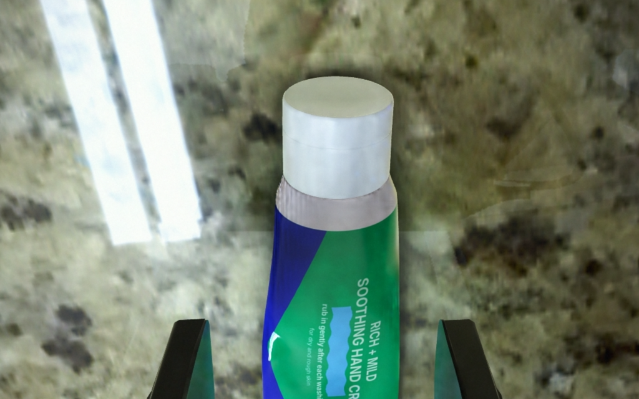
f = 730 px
Prompt: Estimate the camera's range to the point at column 76, row 295. Use mm.
Response: 190 mm.

Prompt: Need the farther of the point at column 149, row 141 and the point at column 344, row 150 from the camera.
Response: The point at column 149, row 141.

Prompt: Could you estimate how far the point at column 0, row 285 is from the camera in mm?
Response: 188 mm.

Prompt: Compute the depth of the point at column 9, row 309 in camera coordinates. Use mm.
Response: 191 mm.

Prompt: Quick check: how far is the point at column 76, row 295 from the point at column 149, row 141 in mm?
Response: 48 mm.

Prompt: need distance the point at column 559, row 96 to the point at column 190, row 4
Use mm.
Response: 86 mm.

Prompt: How far off is the point at column 559, row 96 from whoever took this picture in mm?
Response: 167 mm.

